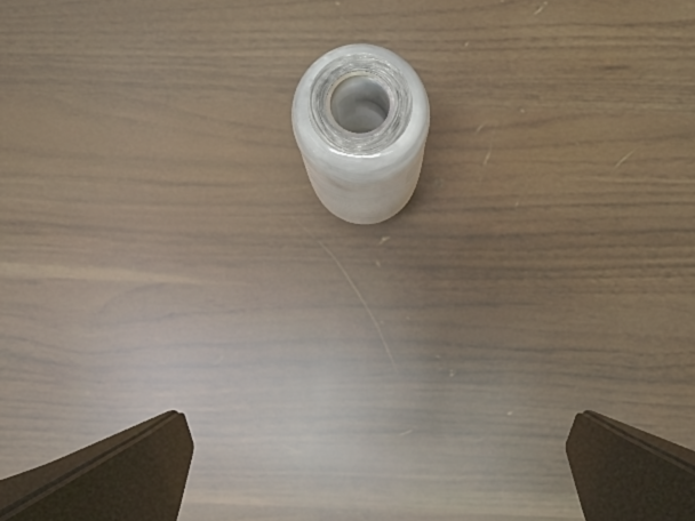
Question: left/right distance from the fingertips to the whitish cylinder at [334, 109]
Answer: Left 1.4 centimeters

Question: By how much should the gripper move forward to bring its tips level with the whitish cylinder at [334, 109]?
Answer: 13.9 centimeters

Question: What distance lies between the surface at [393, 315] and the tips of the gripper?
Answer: 18.9 centimeters

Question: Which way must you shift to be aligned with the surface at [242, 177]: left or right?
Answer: Left

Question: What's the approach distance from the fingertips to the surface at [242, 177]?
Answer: 20.0 centimeters

